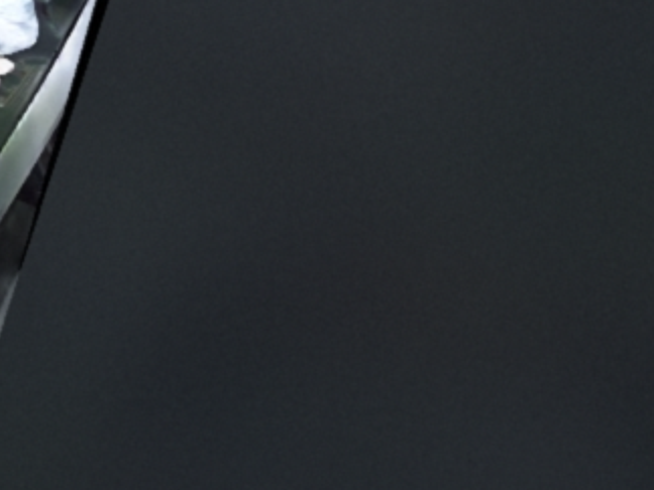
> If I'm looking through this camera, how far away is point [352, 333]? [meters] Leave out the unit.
2.13
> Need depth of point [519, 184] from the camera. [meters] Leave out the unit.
2.30
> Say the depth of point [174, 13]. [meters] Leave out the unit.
2.28
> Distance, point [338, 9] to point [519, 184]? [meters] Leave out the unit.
0.33
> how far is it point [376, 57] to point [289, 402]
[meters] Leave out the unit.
0.51
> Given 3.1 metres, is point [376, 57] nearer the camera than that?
yes
